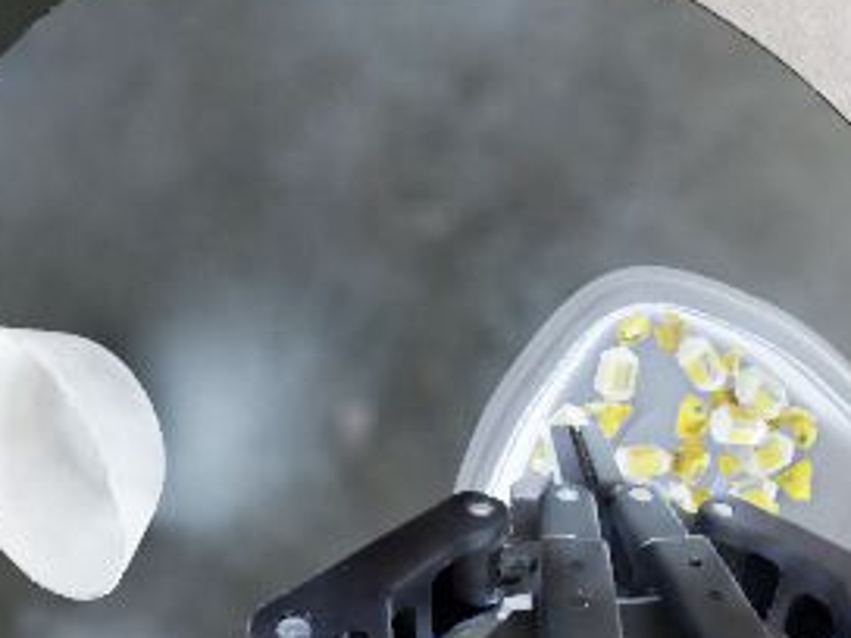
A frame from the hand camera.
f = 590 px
- TCP delta to the bowl @ (x=26, y=464): left 12.9 inches / down 3.1 inches / forward 5.0 inches
- the sweet @ (x=611, y=420) forward offset from the jaw tips along the gripper's pointing direction: 3.5 inches
- left or right from the gripper to the sweet @ (x=611, y=420): right
